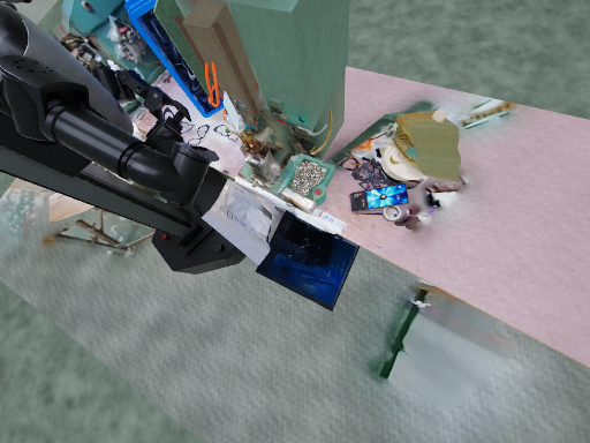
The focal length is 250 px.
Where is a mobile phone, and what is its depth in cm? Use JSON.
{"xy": [401, 193], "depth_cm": 86.3}
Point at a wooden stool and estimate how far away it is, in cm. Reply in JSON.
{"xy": [62, 204], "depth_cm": 152.3}
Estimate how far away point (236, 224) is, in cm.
116.8
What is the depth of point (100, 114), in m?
0.66
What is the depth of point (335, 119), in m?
0.92
